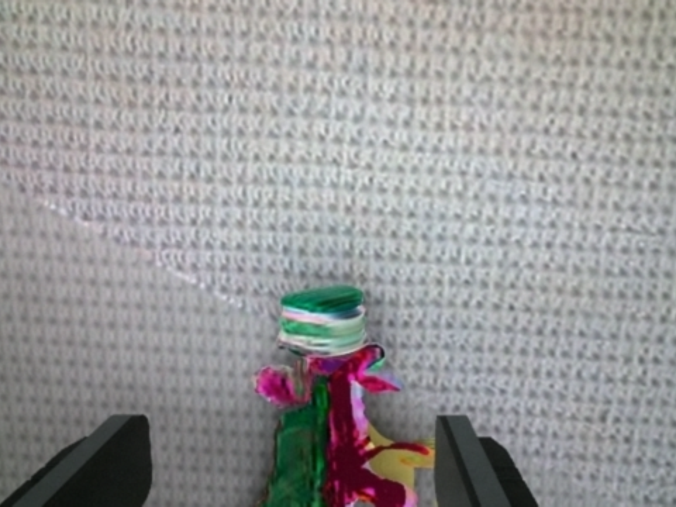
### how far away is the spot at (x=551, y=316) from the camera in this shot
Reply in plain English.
Looks like 23.1cm.

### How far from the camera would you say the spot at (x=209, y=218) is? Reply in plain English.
Looks like 23.2cm.

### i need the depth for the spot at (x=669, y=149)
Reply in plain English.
Somewhere near 21.6cm.

